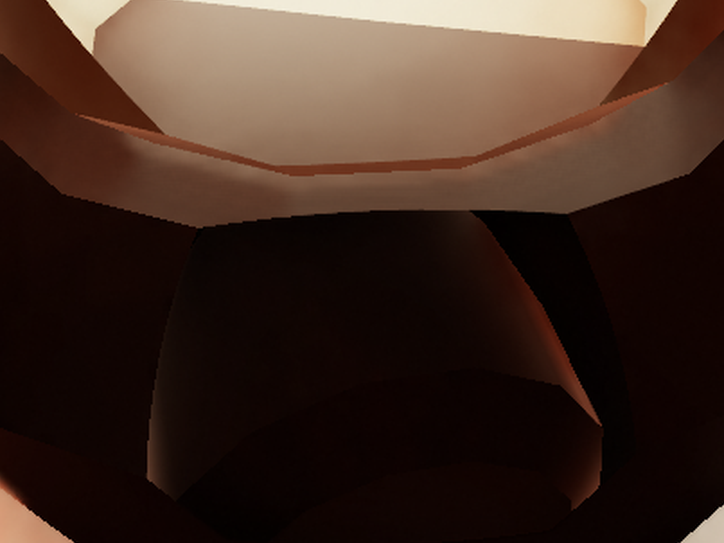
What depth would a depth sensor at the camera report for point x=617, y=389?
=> 1.6 inches.
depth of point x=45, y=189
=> 0.8 inches.
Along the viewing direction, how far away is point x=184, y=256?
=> 0.7 inches.
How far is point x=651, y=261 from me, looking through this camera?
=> 0.7 inches.
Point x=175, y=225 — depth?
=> 0.7 inches.
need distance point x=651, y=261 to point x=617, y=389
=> 0.9 inches.
